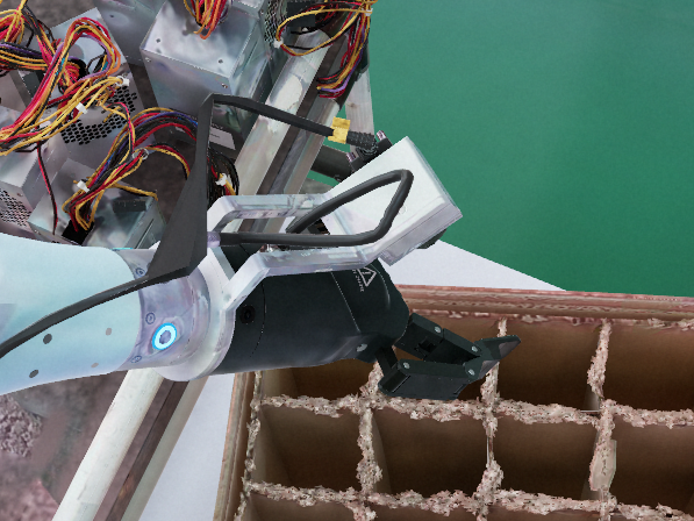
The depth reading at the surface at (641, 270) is 211.7 cm.
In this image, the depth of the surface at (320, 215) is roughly 74.1 cm.
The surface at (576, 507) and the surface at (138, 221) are 40.7 cm apart.
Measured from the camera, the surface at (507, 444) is 124.7 cm away.
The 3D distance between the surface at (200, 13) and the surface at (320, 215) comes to 56.2 cm.
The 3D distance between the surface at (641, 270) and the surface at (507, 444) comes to 92.6 cm.
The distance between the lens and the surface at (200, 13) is 126.0 cm.
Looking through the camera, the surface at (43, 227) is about 119.0 cm away.
